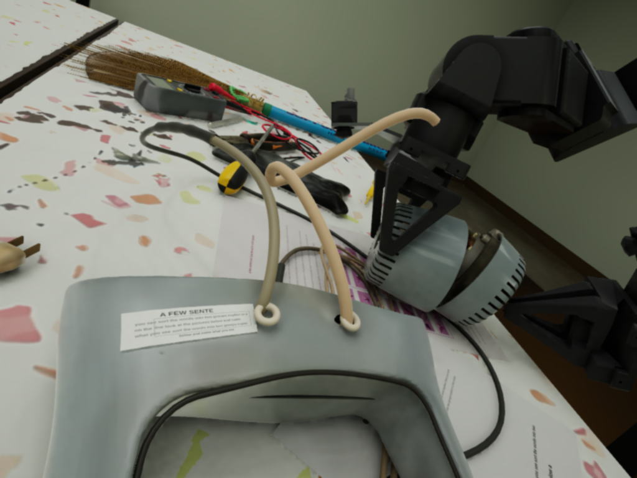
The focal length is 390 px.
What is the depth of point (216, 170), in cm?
51.4
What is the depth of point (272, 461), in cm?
21.8
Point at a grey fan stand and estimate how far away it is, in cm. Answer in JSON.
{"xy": [190, 350], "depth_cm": 16.7}
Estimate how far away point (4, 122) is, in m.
0.408
